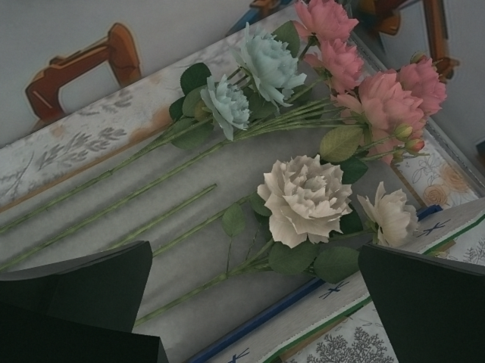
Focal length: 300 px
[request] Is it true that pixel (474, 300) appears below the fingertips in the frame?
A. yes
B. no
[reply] A
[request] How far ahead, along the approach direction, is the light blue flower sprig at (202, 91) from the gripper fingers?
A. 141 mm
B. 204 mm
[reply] B
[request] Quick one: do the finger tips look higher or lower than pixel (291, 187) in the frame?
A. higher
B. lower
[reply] B
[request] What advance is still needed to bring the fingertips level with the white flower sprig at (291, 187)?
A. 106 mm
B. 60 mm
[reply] A
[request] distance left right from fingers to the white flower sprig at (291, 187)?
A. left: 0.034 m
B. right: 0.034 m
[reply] B
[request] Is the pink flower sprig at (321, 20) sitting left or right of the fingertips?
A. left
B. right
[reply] B
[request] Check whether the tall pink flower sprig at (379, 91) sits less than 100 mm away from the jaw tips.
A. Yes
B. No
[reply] B
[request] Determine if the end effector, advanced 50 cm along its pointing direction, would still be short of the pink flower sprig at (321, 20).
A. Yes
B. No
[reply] B
